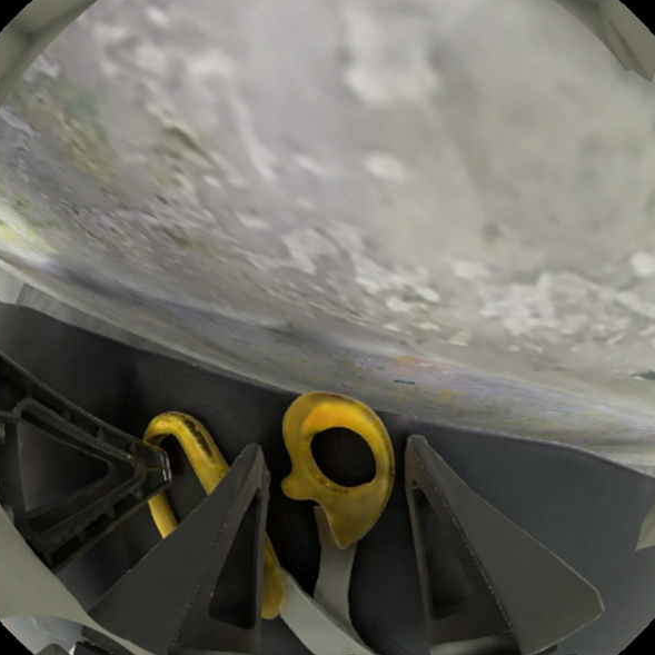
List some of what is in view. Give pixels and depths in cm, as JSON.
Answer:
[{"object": "yellow handled scissors", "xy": [331, 632], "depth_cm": 7.3}]

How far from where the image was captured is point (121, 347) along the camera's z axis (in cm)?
12.9

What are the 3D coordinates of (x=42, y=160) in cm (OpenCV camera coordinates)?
(-9.5, -5.6, 5.8)

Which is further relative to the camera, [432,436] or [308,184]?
[432,436]

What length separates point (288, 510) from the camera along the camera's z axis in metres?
0.099

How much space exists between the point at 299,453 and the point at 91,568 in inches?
5.79

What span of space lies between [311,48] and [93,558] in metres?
0.210

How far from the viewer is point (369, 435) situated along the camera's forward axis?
96mm

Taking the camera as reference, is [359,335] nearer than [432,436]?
No

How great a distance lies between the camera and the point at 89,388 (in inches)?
4.85

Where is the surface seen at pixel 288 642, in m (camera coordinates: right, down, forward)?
(-0.016, 0.132, 0.077)

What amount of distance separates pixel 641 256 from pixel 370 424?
0.090 m

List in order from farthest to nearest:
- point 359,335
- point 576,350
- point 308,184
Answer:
point 359,335 → point 576,350 → point 308,184

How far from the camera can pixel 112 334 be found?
973 millimetres

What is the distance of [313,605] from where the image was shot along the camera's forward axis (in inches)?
3.07

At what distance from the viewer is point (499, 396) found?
171 millimetres

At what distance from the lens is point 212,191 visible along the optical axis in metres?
0.064

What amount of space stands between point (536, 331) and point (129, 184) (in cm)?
12.8
